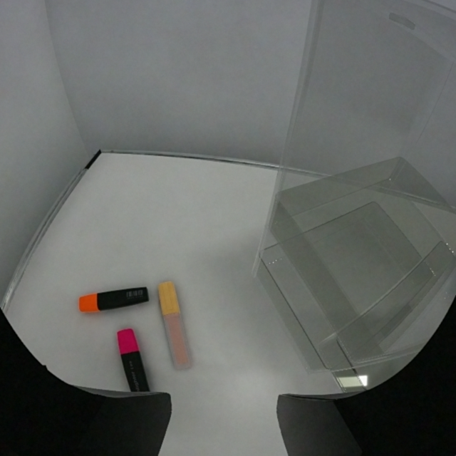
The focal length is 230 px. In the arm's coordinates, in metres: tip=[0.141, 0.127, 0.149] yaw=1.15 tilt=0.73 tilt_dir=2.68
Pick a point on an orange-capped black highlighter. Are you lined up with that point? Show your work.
Orange-capped black highlighter: at (105, 304)
Going straight down, the gripper lands at: (221, 383)
Offset right in the picture: about -0.155 m
Offset up in the picture: about 0.087 m
Picture right, in the arm's axes = (cos(yaw), sin(yaw)) = (cos(1.15), sin(1.15)) = (0.408, 0.913)
Picture up, in the arm's axes = (-sin(yaw), cos(yaw)) = (-0.913, 0.408)
Move = offset right * picture right + offset up * picture up = -0.155 * (0.408, 0.913) + 0.087 * (-0.913, 0.408) = (-0.143, -0.106) m
Goal = tip + move = (0.141, 0.127) + (-0.143, -0.106) = (-0.002, 0.021) m
Distance to move = sqrt((-0.143)^2 + (-0.106)^2) = 0.178 m
Lined up (within 0.02 m)? 0.178 >= 0.02, so no
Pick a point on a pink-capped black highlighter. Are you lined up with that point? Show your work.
Pink-capped black highlighter: at (132, 364)
Going straight down, the gripper lands at: (221, 383)
Offset right in the picture: about -0.105 m
Offset up in the picture: about 0.014 m
Picture right, in the arm's axes = (cos(yaw), sin(yaw)) = (cos(1.15), sin(1.15)) = (0.408, 0.913)
Picture up, in the arm's axes = (-sin(yaw), cos(yaw)) = (-0.913, 0.408)
Move = offset right * picture right + offset up * picture up = -0.105 * (0.408, 0.913) + 0.014 * (-0.913, 0.408) = (-0.056, -0.090) m
Goal = tip + move = (0.141, 0.127) + (-0.056, -0.090) = (0.085, 0.037) m
Distance to move = sqrt((-0.056)^2 + (-0.090)^2) = 0.106 m
Lined up (within 0.02 m)? 0.106 >= 0.02, so no
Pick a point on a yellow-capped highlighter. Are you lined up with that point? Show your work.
Yellow-capped highlighter: at (176, 344)
Going straight down, the gripper lands at: (221, 383)
Offset right in the picture: about -0.053 m
Offset up in the picture: about 0.045 m
Picture right, in the arm's axes = (cos(yaw), sin(yaw)) = (cos(1.15), sin(1.15)) = (0.408, 0.913)
Picture up, in the arm's axes = (-sin(yaw), cos(yaw)) = (-0.913, 0.408)
Move = offset right * picture right + offset up * picture up = -0.053 * (0.408, 0.913) + 0.045 * (-0.913, 0.408) = (-0.063, -0.030) m
Goal = tip + move = (0.141, 0.127) + (-0.063, -0.030) = (0.078, 0.097) m
Distance to move = sqrt((-0.063)^2 + (-0.030)^2) = 0.070 m
Lined up (within 0.02 m)? 0.070 >= 0.02, so no
